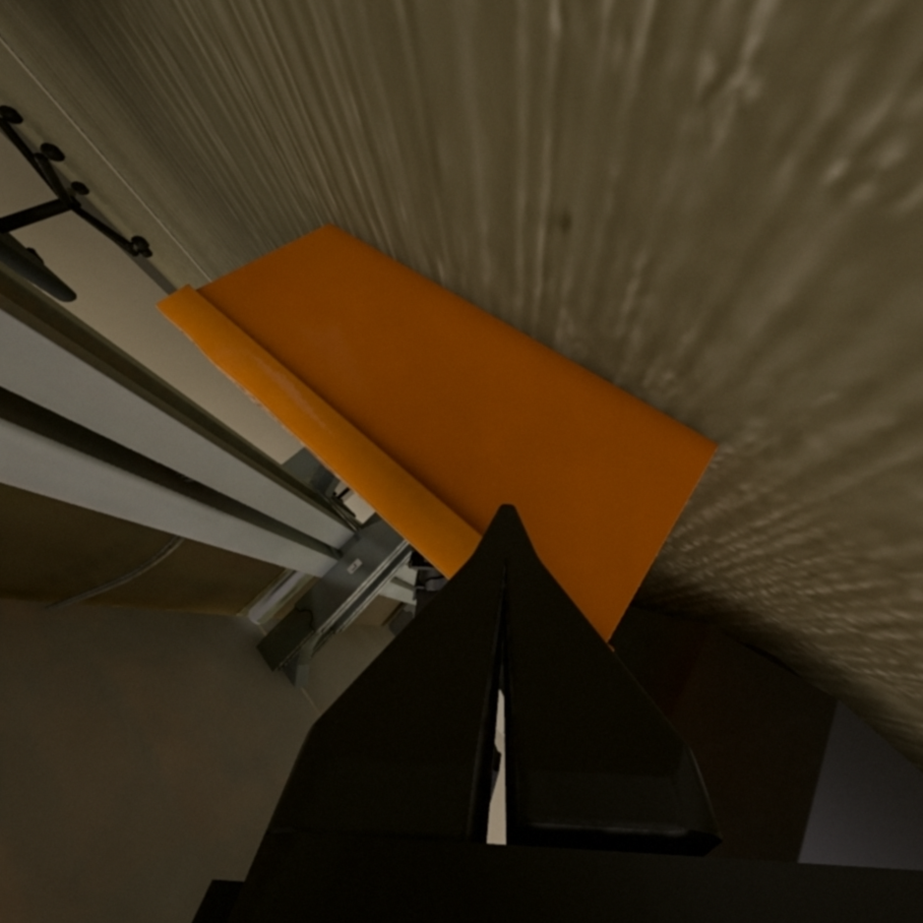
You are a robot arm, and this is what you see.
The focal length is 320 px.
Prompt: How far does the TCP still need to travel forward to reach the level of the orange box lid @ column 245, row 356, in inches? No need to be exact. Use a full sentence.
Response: In the pointing direction, the distance still to close between the jaws and the orange box lid @ column 245, row 356 is 5 in.

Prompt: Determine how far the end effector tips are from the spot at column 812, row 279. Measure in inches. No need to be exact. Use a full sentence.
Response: Measured from the fingertips, the spot at column 812, row 279 is 6 in away.

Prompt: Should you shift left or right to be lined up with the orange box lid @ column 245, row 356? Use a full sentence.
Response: The lateral correction needed for the orange box lid @ column 245, row 356 is to the left.

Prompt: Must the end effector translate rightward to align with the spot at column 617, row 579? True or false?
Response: True.

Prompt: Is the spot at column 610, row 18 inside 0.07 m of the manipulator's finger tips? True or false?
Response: False.

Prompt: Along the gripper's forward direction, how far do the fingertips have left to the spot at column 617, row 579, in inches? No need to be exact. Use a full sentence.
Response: Moving straight along its axis, the tool tip reaches the level of the spot at column 617, row 579 after 1 in.

